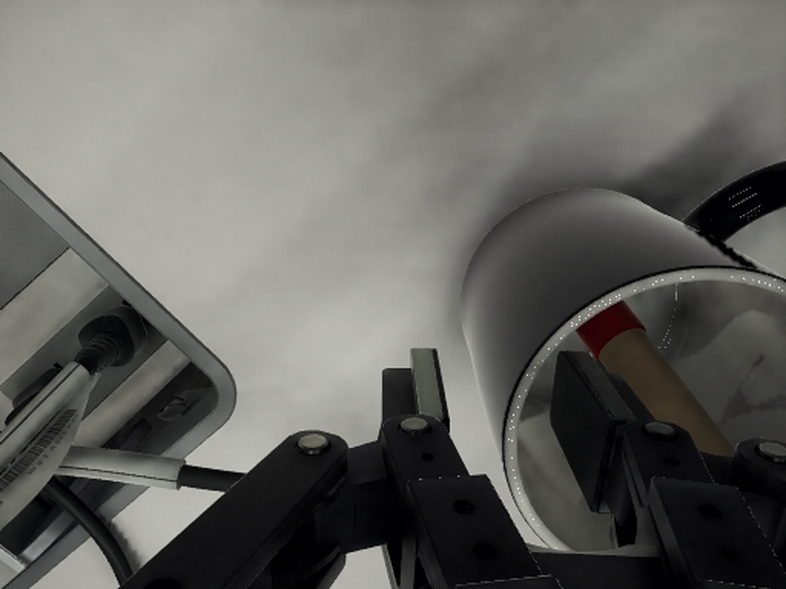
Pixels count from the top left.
### What vertical correction in the tool frame aligns the tool tip with the spot at 435,140?
Up 5.2 centimeters

### which direction should the robot hand go, and how much, to face the spot at 295,114 straight on
Left 5.6 centimeters, up 6.0 centimeters

### Which one is the hand closer to, the spot at 364,394 or the plug at pixel 106,335?
The spot at 364,394

### I'm aiming for the spot at 435,140: left or right from here?
Left

